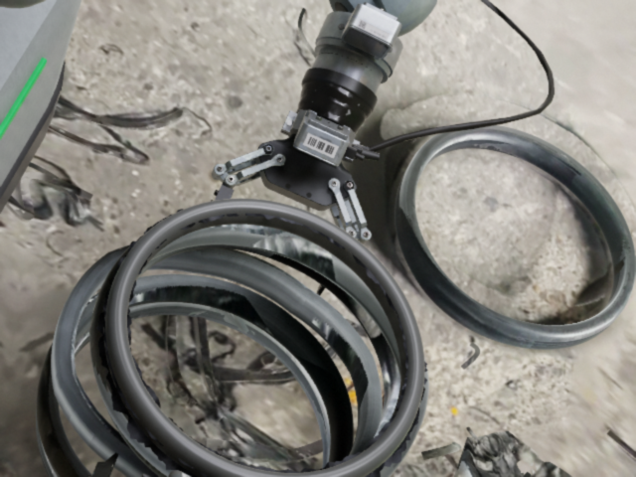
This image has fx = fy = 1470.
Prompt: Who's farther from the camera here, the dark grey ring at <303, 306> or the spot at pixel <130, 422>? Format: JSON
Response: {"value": "dark grey ring at <303, 306>"}

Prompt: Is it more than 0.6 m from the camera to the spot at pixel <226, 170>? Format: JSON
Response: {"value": true}

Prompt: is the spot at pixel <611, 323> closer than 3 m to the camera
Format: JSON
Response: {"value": true}

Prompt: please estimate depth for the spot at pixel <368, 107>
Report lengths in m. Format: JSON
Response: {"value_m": 1.29}

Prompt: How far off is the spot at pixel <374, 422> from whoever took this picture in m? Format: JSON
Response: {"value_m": 1.20}

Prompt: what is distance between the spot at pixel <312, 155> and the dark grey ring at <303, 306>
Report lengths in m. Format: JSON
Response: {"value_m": 0.13}

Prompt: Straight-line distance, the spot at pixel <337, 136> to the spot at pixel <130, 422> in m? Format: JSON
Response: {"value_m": 0.32}

